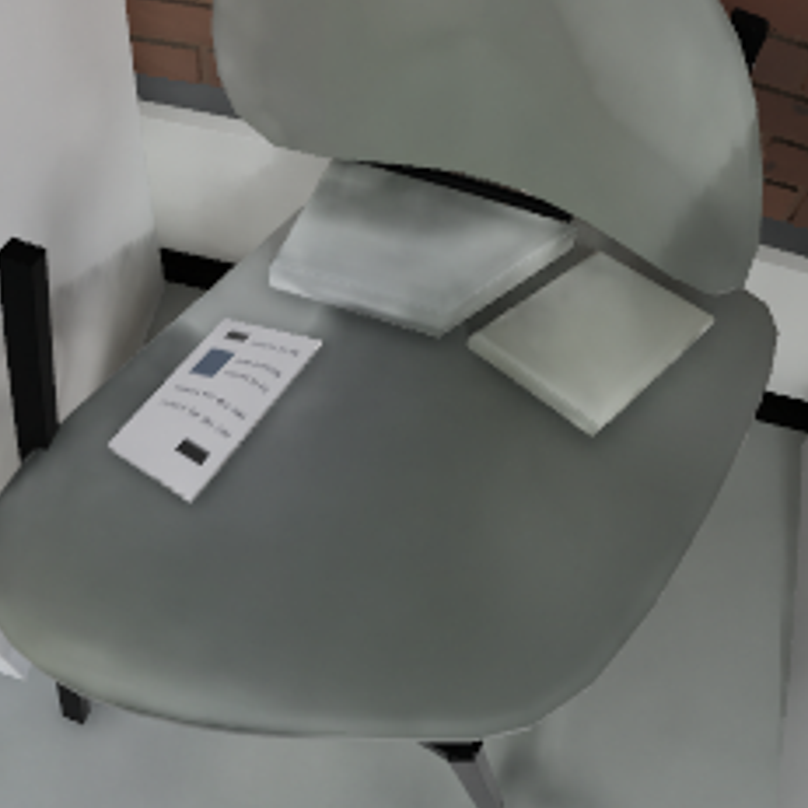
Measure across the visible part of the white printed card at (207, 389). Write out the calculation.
Actual span ≈ 7.2 cm
Edges: (181, 367), (252, 426)
Span in pixels = √((252 − 181)² + (426 − 367)²) = 92 px
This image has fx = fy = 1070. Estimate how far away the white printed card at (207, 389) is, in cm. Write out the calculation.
Distance = focal length × actual span ÷ span in pixels = 1070 × 7.2 ÷ 92 = 83.7 cm
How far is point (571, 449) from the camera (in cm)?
80.0
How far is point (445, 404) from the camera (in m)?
0.808
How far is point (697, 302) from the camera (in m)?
0.875
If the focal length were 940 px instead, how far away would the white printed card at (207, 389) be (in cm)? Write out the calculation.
Distance = focal length × actual span ÷ span in pixels = 940 × 7.2 ÷ 92 = 73.6 cm
